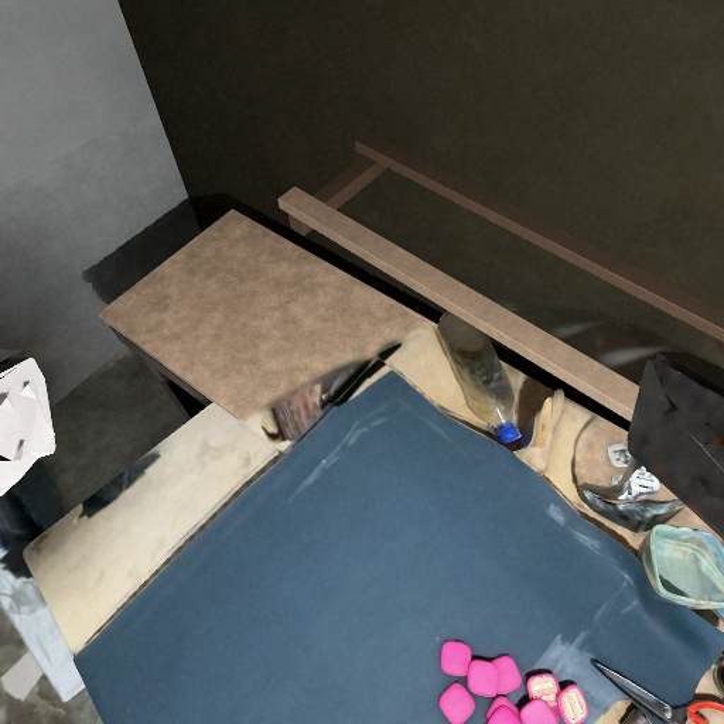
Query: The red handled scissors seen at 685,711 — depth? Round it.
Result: 60 centimeters
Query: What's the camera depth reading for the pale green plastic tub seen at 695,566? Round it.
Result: 71 centimeters
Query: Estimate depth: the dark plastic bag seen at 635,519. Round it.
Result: 73 centimeters
